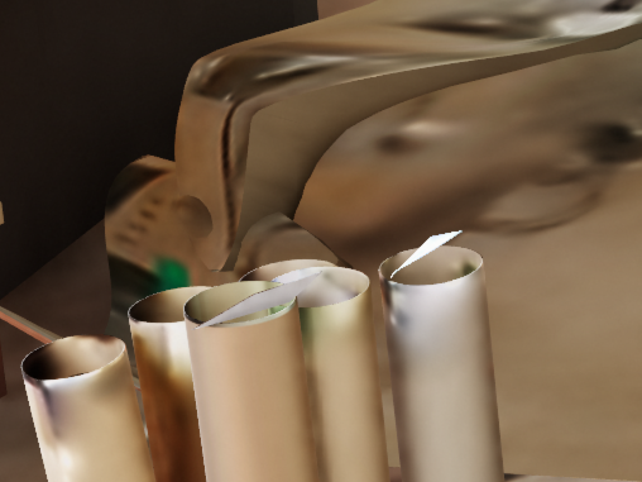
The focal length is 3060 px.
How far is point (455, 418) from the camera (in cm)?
337.6
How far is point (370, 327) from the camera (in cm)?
327.0
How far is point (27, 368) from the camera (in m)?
3.304
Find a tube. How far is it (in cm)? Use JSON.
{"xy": [458, 338], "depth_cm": 334.4}
